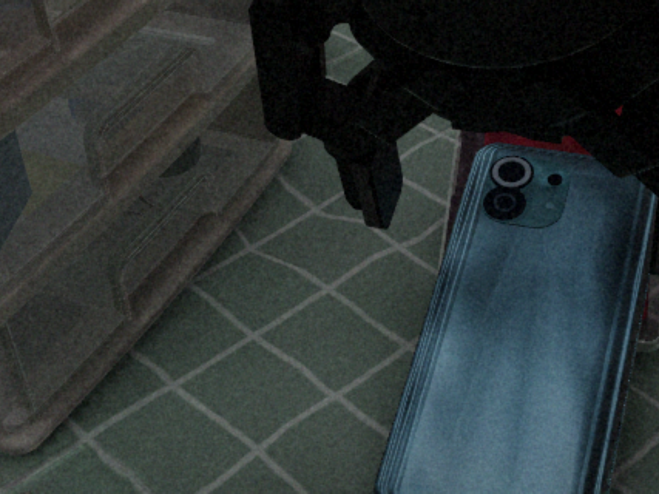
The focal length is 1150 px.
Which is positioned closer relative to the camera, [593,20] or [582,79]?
[593,20]

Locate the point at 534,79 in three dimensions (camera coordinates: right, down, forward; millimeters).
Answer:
(51, -42, 286)

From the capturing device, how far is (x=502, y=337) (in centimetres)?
41.0

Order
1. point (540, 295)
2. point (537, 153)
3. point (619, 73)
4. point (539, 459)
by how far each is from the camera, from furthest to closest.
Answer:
point (537, 153), point (540, 295), point (539, 459), point (619, 73)

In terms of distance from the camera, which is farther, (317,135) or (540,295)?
(540,295)

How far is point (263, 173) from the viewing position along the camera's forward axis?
0.54 m

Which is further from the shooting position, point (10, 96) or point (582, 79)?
point (10, 96)

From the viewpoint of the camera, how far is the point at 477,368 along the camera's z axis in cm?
40.4

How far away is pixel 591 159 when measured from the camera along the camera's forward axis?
44.9 centimetres

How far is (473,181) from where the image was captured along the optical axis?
0.45 m

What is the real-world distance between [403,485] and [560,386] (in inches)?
2.54

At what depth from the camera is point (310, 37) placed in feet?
1.03

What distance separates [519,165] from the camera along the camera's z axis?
1.480ft

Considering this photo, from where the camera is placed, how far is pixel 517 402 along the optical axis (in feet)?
1.29

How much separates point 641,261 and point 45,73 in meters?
0.22

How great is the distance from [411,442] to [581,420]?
58 millimetres

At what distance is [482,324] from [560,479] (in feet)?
0.21

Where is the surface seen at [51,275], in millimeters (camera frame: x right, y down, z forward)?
(-97, 10, 399)

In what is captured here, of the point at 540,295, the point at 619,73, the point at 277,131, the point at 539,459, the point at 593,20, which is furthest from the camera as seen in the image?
the point at 540,295

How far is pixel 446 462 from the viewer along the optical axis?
1.264ft

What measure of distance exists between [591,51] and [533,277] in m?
0.15

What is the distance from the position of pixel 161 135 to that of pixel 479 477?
184mm

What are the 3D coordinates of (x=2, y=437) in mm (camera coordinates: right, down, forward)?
(-119, 69, 415)
